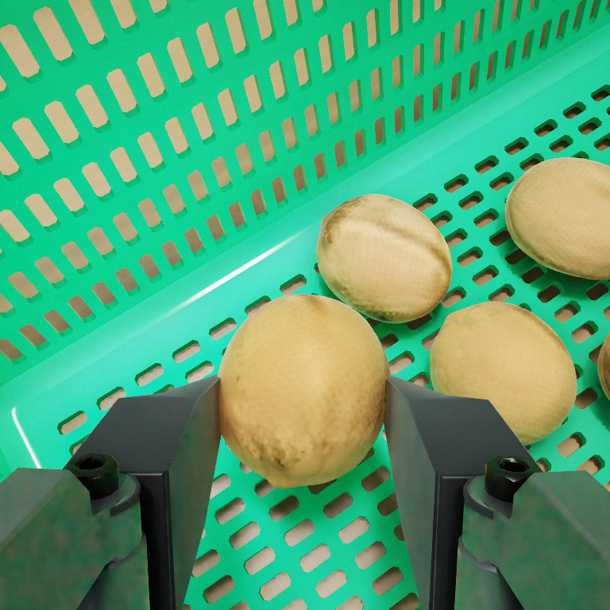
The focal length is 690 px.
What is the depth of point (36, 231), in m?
0.153
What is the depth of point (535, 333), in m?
0.160
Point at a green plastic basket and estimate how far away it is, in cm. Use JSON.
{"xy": [79, 358], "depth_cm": 18.9}
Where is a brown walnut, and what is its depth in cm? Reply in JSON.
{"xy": [301, 349], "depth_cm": 11.8}
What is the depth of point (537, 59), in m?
0.215
